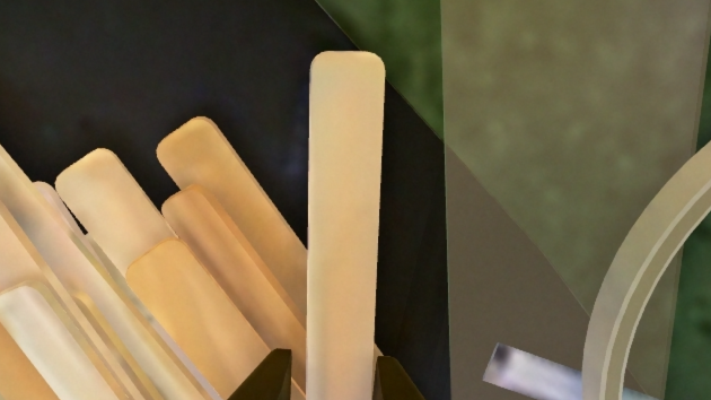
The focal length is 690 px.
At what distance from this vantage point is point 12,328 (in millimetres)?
107

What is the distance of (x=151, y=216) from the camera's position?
11.1cm

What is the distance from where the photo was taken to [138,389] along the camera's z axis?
114 mm

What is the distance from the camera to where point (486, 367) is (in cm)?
11.4

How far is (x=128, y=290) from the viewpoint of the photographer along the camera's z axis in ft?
0.381

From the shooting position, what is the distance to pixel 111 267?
115 mm

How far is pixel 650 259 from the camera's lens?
99 mm

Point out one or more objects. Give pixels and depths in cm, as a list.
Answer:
- plain wooden stick (189, 295): 11.2 cm
- thin beige ring (619, 293): 10.2 cm

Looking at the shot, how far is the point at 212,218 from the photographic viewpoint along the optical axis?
0.108m

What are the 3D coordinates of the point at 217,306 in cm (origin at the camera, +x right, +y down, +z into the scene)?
(-2.3, 1.8, 11.4)

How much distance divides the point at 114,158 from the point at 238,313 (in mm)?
32

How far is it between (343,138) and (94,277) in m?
0.046

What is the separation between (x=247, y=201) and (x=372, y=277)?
0.077 ft

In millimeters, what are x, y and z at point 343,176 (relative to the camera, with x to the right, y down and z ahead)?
(-2, -3, 104)
